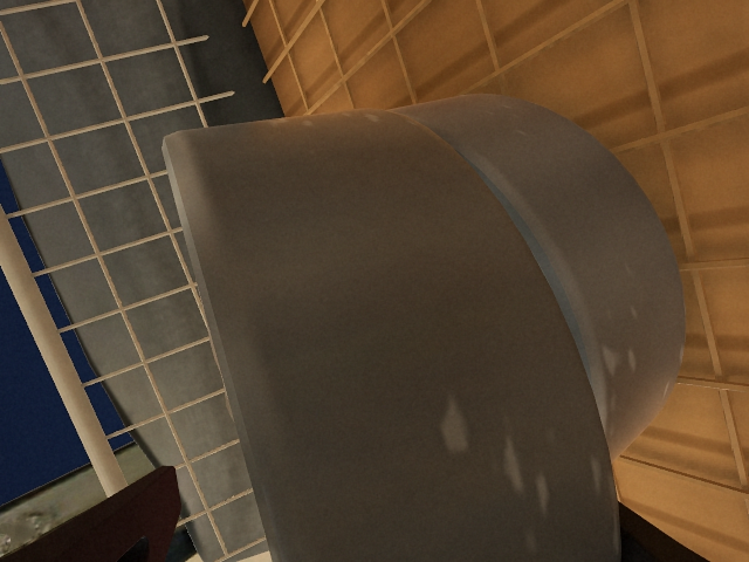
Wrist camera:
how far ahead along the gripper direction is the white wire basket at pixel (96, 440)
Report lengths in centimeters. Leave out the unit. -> 13.5
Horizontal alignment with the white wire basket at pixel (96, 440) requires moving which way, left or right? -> left
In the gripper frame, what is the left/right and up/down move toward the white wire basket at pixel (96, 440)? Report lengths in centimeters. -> left by 17.0, then down by 10.3
